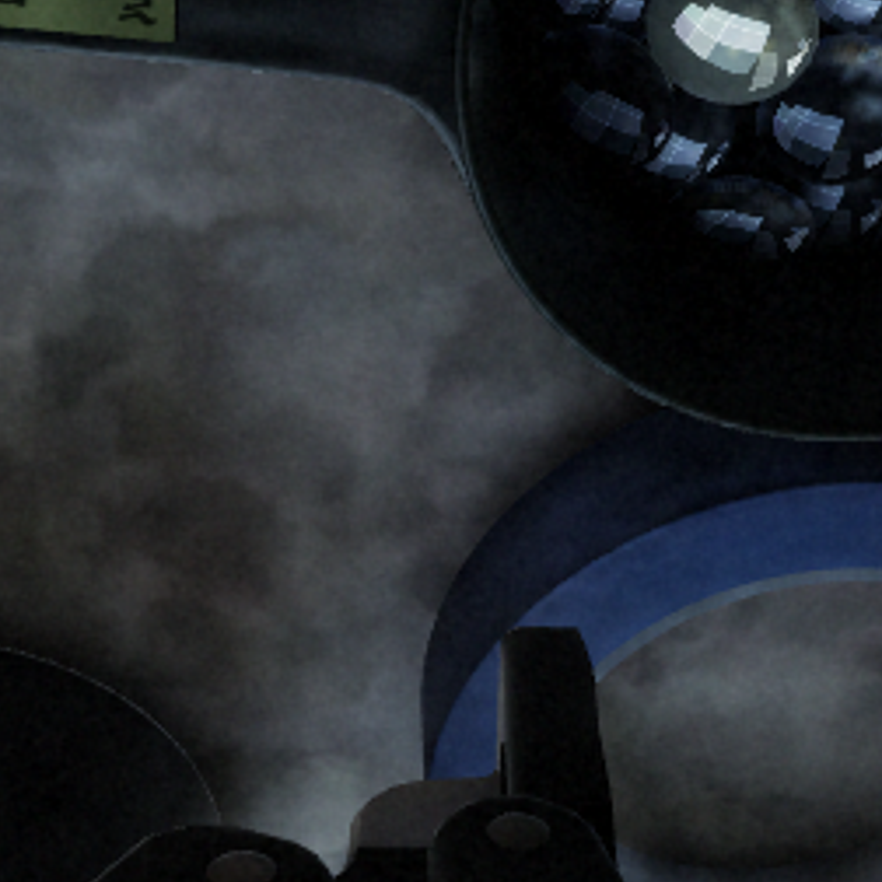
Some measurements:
Checking: how far is the small rounded bead at pixel (764, 26) from my camera right now, in mm? around 184 mm
Estimate the true distance between the small rounded bead at pixel (764, 26) and the bead at pixel (614, 106). Answer in mm. around 18 mm
how wide would u say the bead at pixel (614, 106) is
Answer in mm. around 17 mm
